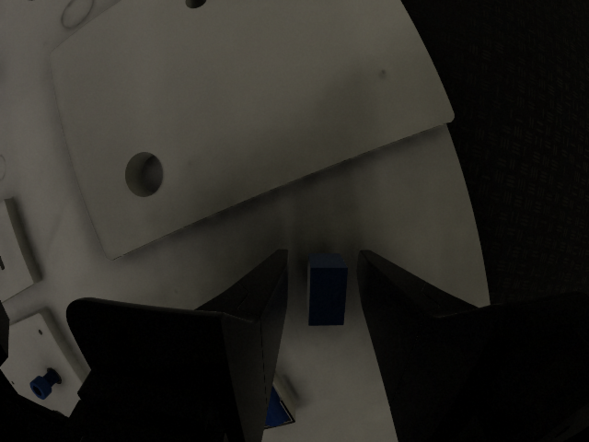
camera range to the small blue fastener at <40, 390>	4.2 inches.
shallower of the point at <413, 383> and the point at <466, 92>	The point at <413, 383>.
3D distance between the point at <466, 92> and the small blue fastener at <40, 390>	10.8 inches.
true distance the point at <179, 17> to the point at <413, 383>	5.7 inches.
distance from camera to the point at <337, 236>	4.7 inches.
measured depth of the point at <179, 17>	3.6 inches.
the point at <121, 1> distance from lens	3.5 inches.
